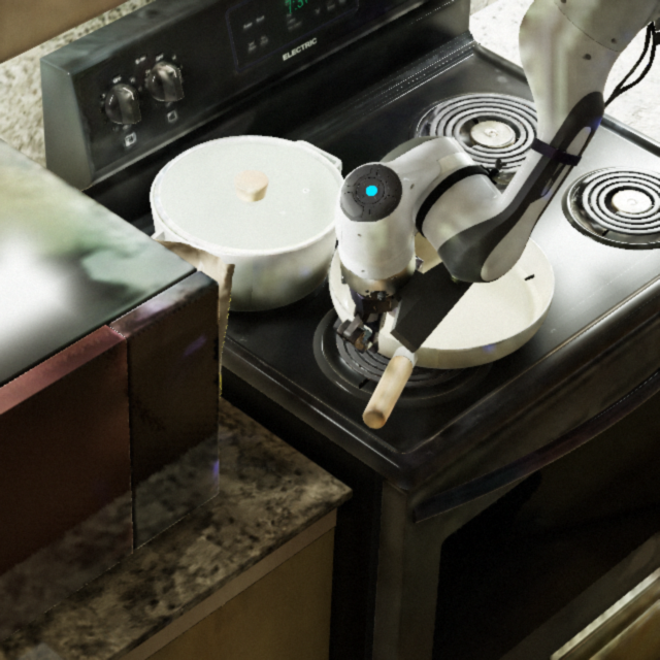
The point at (474, 523) and the range knob at (168, 79) sit about 69 cm from each other.
Relative to the camera, the point at (248, 512) sits at a depth of 284 cm.
The straight-line distance between the point at (656, 599) and the pot lid at (246, 210) is 101 cm.
Measured from the camera, the closer of the point at (191, 373) and the point at (656, 599) is the point at (191, 373).
The distance separating the point at (453, 469) and the point at (501, 453) is roughly 10 cm.
The camera is separated from the pot lid at (246, 210) by 299 cm.
The point at (453, 469) appears at a camera distance of 289 cm.
